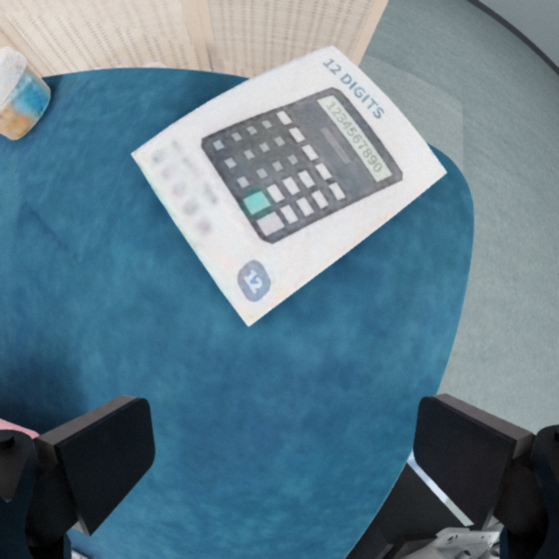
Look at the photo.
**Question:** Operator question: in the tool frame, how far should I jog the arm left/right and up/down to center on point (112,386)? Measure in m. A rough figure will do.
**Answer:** Move 0.12 m left and 0.02 m down.

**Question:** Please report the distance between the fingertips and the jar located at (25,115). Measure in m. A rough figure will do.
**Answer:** Something like 0.31 m.

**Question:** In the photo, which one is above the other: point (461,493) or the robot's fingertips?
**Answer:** The robot's fingertips appear above point (461,493) in the photo.

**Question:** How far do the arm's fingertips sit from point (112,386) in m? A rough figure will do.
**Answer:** Something like 0.15 m.

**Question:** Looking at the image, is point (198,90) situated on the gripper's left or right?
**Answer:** Should be left.

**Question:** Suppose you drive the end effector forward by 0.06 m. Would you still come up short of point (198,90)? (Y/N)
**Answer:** Y

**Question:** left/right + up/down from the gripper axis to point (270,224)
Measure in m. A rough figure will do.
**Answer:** Shift 0.01 m left and 0.08 m up.

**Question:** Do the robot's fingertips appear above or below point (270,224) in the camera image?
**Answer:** The robot's fingertips appear below point (270,224) in the camera image.

